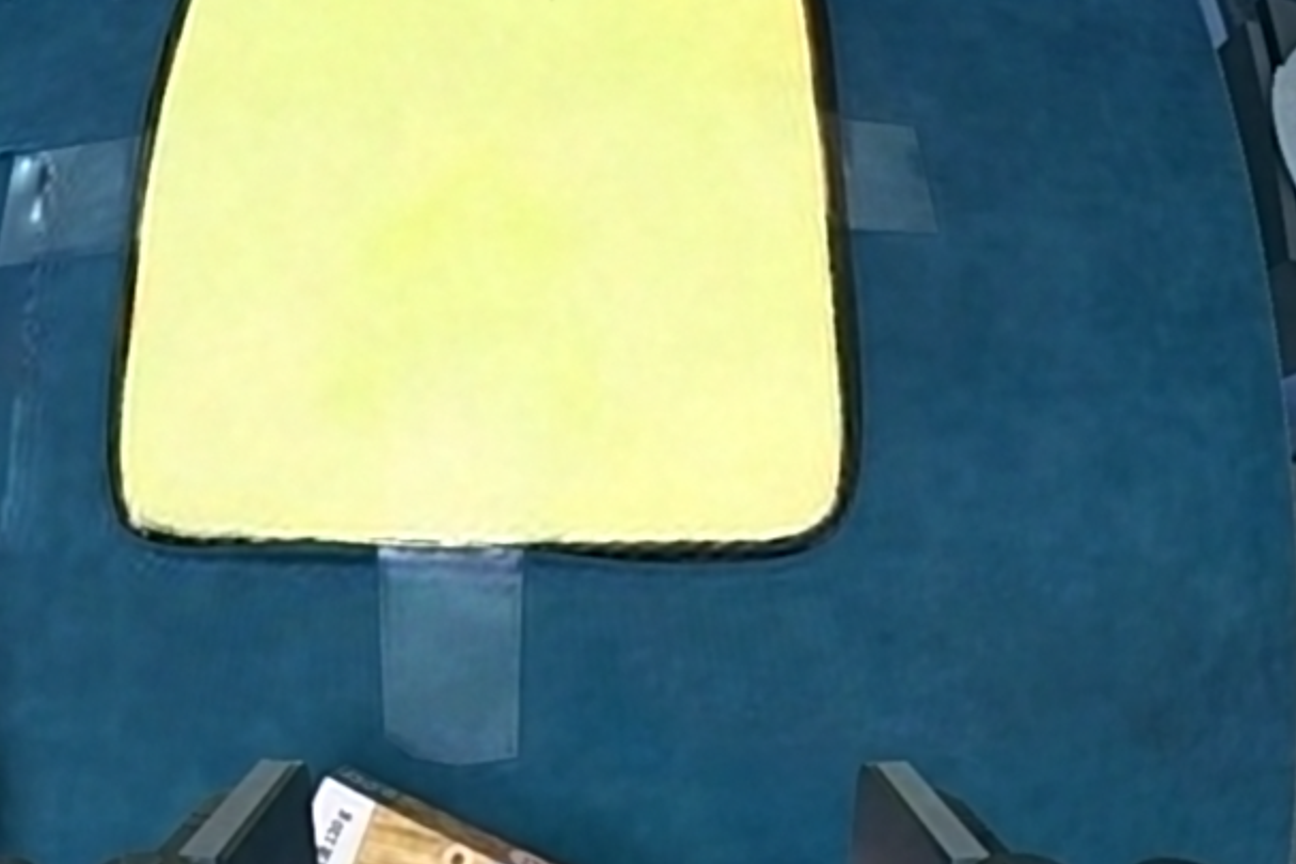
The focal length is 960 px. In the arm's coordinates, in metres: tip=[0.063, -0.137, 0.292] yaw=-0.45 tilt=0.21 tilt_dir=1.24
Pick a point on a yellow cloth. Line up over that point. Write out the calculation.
Yellow cloth: pixel (641, 314)
Spot straight below the gripper: (597, 698)
Gap right in the image ≈ 0.015 m
Gap up in the image ≈ 0.143 m
Image right, in the arm's axes = (cos(yaw), sin(yaw)) = (cos(-0.45), sin(-0.45)) = (0.900, -0.435)
Image up, in the arm's axes = (-sin(yaw), cos(yaw)) = (0.435, 0.900)
Move = gap right × image right + gap up × image up = 0.015 × (0.900, -0.435) + 0.143 × (0.435, 0.900) = (0.076, 0.122) m
Goal = tip + move = (0.063, -0.137) + (0.076, 0.122) = (0.139, -0.015) m
Distance to move = √(0.076² + 0.122²) = 0.144 m
Lined up to begin with (within 0.02 m)? 0.144 ≥ 0.02, so no
